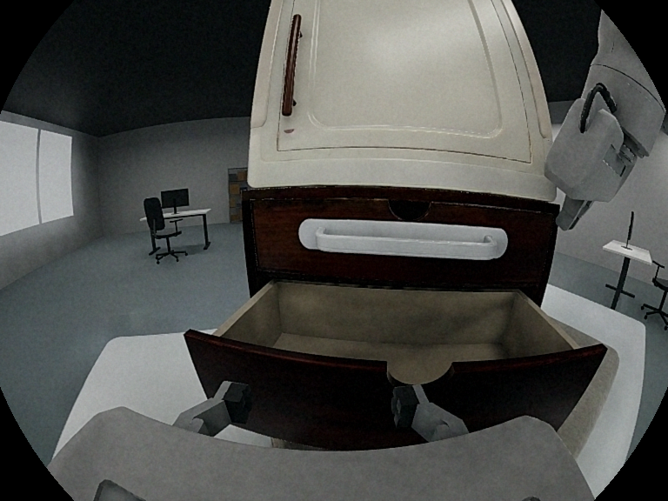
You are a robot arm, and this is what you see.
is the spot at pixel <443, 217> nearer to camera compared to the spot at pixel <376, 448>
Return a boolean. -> False
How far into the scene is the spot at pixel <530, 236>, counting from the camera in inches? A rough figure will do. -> 8 in.
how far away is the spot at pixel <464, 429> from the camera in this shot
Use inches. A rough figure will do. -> 3 in.
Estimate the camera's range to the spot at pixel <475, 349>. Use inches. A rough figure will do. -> 10 in.
